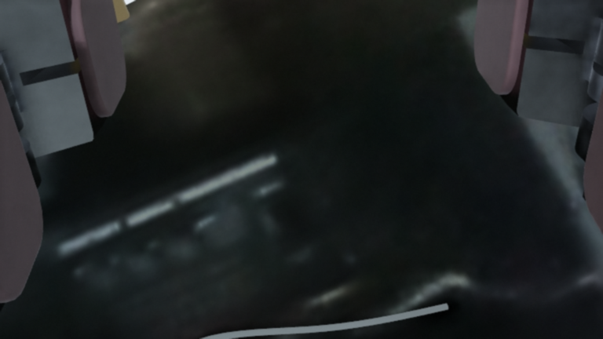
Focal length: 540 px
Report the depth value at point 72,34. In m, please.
In camera coordinates, point 72,34 has a depth of 0.109 m.
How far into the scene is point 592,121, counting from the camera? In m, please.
The distance from the camera to point 592,121 comes out to 0.100 m.
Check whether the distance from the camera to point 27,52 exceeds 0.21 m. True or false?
False.
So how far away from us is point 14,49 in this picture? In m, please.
Measured from the camera, point 14,49 is 0.102 m away.
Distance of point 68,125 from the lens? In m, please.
Measured from the camera, point 68,125 is 0.113 m away.
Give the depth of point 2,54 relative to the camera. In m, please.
Relative to the camera, point 2,54 sits at a depth of 0.100 m.
